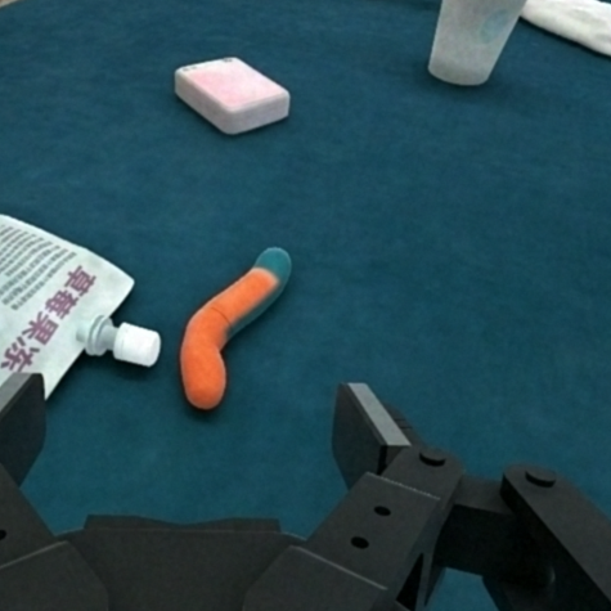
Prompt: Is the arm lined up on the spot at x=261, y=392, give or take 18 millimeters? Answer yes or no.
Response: no

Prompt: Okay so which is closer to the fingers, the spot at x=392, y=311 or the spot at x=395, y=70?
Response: the spot at x=392, y=311

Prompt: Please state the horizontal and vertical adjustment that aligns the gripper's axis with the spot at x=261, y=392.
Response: right: 27 millimeters, then down: 27 millimeters

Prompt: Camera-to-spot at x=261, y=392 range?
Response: approx. 228 millimeters

